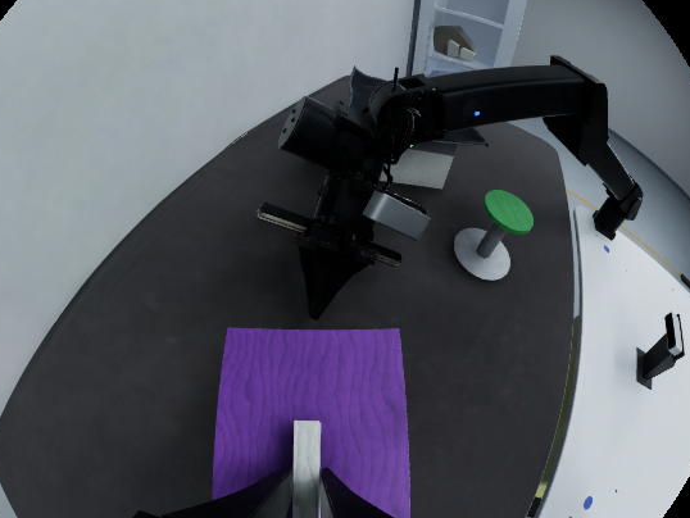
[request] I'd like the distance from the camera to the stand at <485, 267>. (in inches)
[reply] 14.7in
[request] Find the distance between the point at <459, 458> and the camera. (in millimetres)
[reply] 237mm
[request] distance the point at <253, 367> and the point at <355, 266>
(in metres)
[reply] 0.156m
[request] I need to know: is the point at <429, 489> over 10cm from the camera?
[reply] Yes
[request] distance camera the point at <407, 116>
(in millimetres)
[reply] 232mm
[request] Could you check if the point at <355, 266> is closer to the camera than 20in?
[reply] Yes
